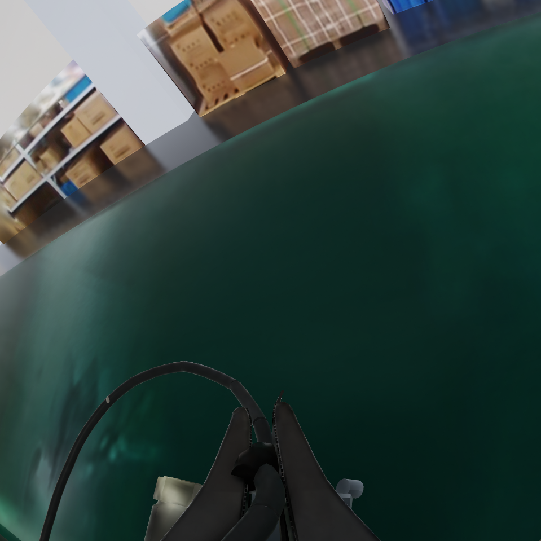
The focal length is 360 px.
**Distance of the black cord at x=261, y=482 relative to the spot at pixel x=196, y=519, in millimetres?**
about 14 mm

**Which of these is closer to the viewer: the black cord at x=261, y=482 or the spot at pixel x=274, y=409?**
the black cord at x=261, y=482

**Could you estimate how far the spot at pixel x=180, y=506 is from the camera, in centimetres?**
about 14.4 cm

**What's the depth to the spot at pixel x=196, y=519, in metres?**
about 0.053 m

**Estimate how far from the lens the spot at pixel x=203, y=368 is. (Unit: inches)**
about 6.4 in

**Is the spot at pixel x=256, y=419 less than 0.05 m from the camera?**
no

